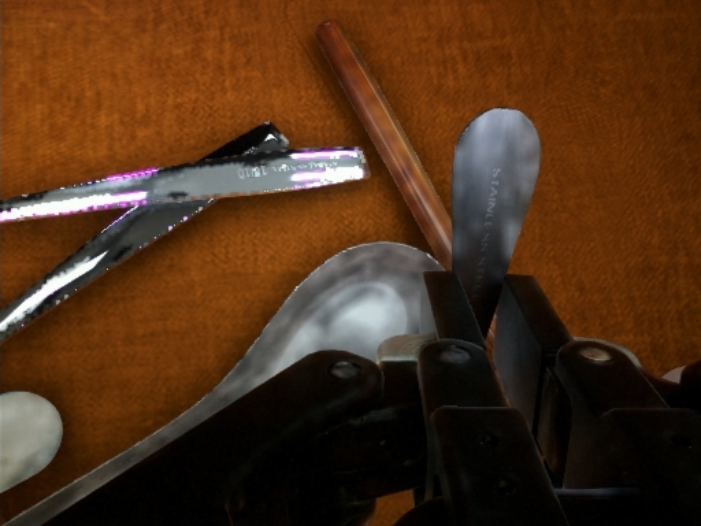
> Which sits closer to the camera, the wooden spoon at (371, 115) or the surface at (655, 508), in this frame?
the surface at (655, 508)
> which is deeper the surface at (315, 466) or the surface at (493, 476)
the surface at (315, 466)
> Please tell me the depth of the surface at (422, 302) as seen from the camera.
163 millimeters
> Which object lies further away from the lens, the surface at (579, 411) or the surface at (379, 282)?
the surface at (379, 282)
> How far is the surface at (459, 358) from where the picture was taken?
120 millimeters
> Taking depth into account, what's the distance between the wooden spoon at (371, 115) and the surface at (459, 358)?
149 millimeters
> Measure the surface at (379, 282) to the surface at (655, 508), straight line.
153 millimeters
